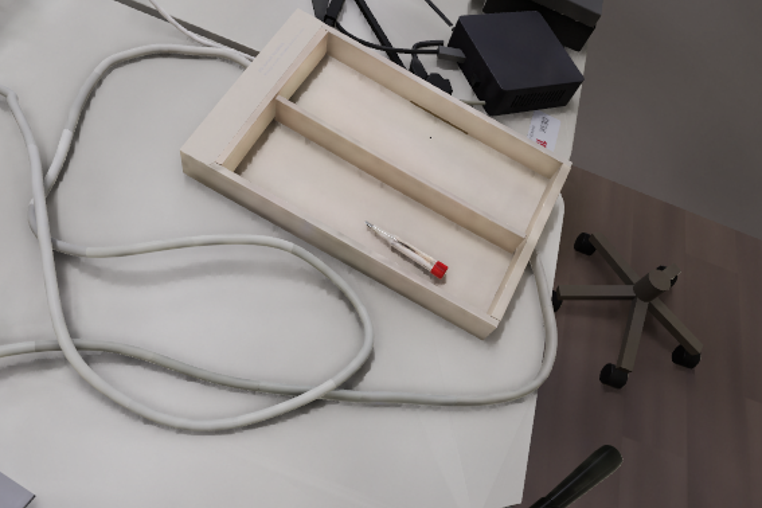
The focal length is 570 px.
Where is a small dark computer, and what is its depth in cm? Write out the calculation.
Position in the image: (522, 70)
Endpoints: (469, 15), (552, 107)
Apparent size = sqrt((552 - 469)^2 + (107 - 15)^2) = 124 px
Physical size ≈ 12.7 cm
Distance from the camera = focal length * physical size / apparent size = 570 * 12.7 / 124 = 58.4 cm
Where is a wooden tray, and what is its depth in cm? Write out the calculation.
Position in the image: (344, 137)
Endpoints: (232, 86), (531, 254)
Apparent size = sqrt((531 - 232)^2 + (254 - 86)^2) = 343 px
Physical size ≈ 28.0 cm
Distance from the camera = focal length * physical size / apparent size = 570 * 28.0 / 343 = 46.5 cm
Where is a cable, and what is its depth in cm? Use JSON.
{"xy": [540, 378], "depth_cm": 44.8}
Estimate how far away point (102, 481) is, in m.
0.355
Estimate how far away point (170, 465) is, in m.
0.368
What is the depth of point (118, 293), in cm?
41.0
